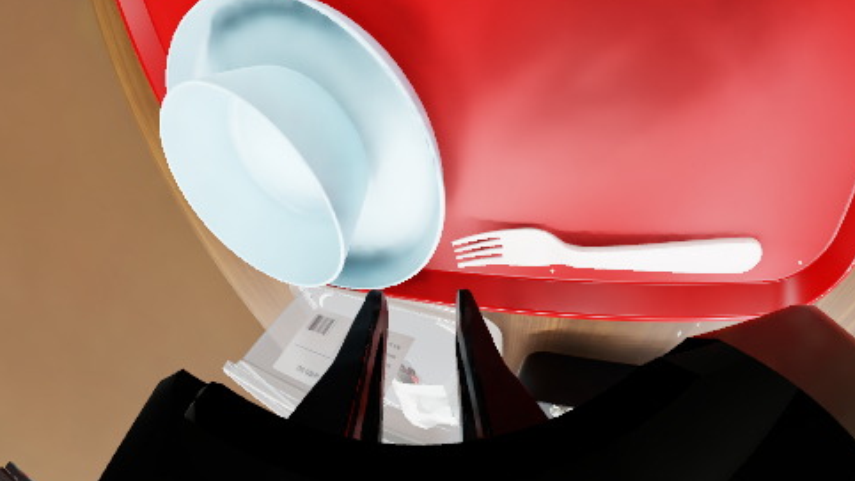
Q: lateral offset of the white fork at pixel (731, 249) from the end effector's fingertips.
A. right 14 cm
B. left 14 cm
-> A
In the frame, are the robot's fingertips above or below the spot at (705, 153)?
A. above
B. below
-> B
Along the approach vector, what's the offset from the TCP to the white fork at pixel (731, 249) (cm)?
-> 1 cm
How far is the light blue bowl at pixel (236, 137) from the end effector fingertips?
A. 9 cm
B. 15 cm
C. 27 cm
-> B
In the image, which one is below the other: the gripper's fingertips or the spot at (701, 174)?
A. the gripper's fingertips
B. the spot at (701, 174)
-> A
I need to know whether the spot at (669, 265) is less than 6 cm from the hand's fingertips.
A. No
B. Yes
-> A
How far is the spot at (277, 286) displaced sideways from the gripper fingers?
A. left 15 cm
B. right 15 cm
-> A
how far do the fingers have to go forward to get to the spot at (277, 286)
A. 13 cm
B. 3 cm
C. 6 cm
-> A
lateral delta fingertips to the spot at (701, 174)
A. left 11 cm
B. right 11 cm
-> B
